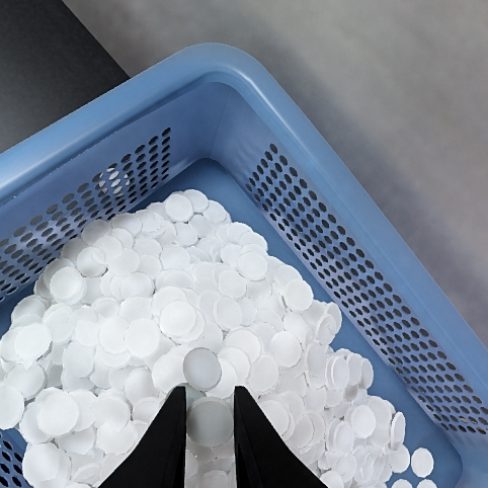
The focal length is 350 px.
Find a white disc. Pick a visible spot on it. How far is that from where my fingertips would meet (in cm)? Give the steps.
Where the fingertips would meet: at (210, 402), depth ≈ 10.6 cm
White disc: at (206, 414), depth ≈ 10.6 cm
Forward = object depth - fingertip depth = 10.6 - 10.6 = 0.0 cm
Right of the fingertips ≈ -0.1 cm
Down from the fingertips ≈ 0.4 cm
Straight-line distance = sqrt(forward^2 + right^2 + down^2) = sqrt(0.0^2 + (-0.1)^2 + 0.4^2) = 0.4 cm
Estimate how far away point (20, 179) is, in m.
0.117
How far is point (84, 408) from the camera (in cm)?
13.3
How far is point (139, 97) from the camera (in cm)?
13.1
